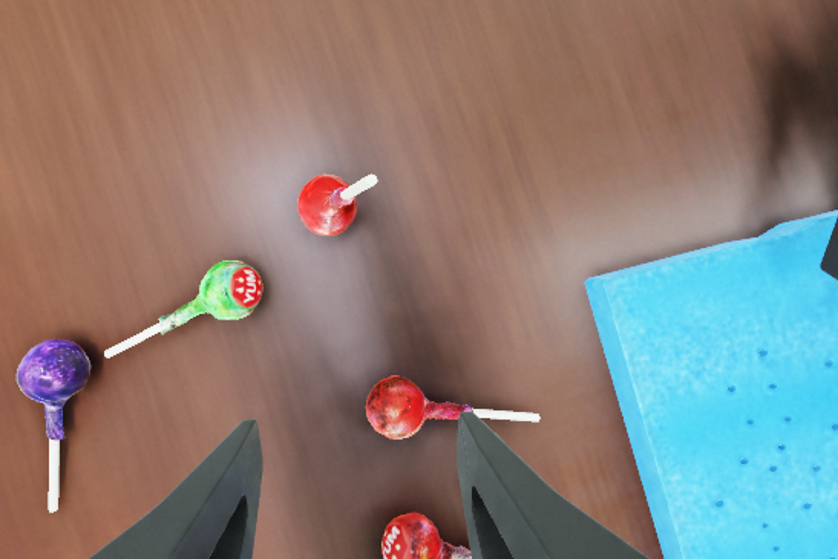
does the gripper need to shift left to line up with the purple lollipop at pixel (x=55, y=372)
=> yes
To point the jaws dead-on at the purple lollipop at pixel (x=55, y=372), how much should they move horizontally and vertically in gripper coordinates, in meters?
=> left by 0.124 meters, down by 0.044 meters
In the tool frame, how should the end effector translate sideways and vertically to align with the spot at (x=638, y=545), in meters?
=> right by 0.129 meters, down by 0.136 meters
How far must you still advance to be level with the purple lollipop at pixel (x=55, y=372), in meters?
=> 0.082 meters
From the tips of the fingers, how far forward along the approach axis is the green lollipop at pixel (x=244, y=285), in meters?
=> 0.098 meters
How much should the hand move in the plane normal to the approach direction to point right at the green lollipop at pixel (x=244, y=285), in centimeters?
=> left by 4.8 centimeters, down by 1.4 centimeters
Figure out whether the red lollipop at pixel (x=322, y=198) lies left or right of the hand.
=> left
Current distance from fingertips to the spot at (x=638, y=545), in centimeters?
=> 19.8 centimeters
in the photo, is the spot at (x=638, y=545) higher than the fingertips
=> no
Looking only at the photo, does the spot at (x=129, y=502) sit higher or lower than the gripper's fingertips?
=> lower
